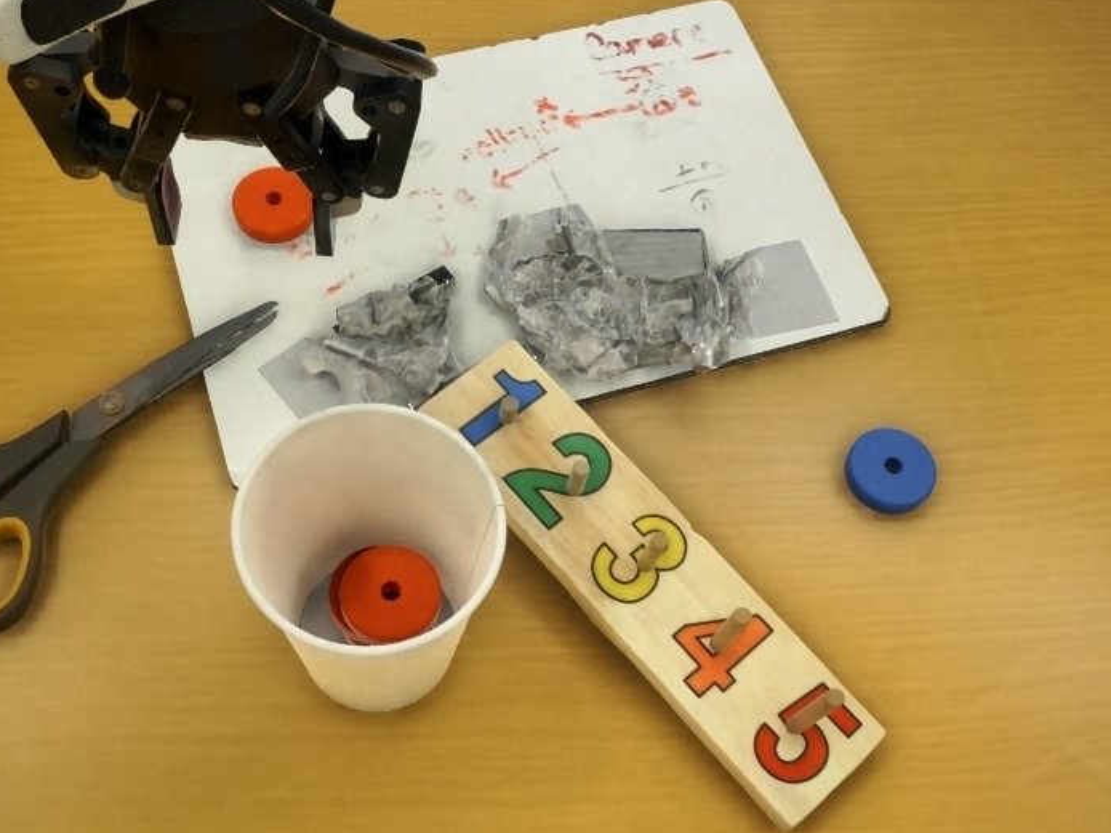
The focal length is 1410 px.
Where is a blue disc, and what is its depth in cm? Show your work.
Location: (868, 450)
Edges: (857, 439), (921, 503)
Span in pixels = √((921 − 857)² + (503 − 439)²) = 91 px
Real span ≈ 3.7 cm
Depth = focal length × real span ÷ span in pixels = 1410 × 3.7 ÷ 91 = 57.3 cm
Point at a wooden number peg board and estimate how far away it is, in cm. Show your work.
Location: (609, 539)
Edges: (457, 379), (837, 784)
Span in pixels = √((837 − 457)² + (784 − 379)²) = 555 px
Real span ≈ 21.4 cm
Depth = focal length × real span ÷ span in pixels = 1410 × 21.4 ÷ 555 = 54.4 cm
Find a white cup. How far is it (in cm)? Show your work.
Location: (292, 543)
Edges: (300, 656), (429, 416)
Span in pixels = √((429 − 300)² + (656 − 416)²) = 272 px
Real span ≈ 9.1 cm
Depth = focal length × real span ÷ span in pixels = 1410 × 9.1 ÷ 272 = 47.2 cm
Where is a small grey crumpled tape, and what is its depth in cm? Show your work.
Location: (405, 362)
Edges: (302, 370), (451, 328)
Span in pixels = √((451 − 302)² + (370 − 328)²) = 155 px
Real span ≈ 6.5 cm
Depth = focal length × real span ÷ span in pixels = 1410 × 6.5 ÷ 155 = 59.1 cm
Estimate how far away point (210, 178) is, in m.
0.65
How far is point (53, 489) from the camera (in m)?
0.56
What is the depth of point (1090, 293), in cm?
65.4
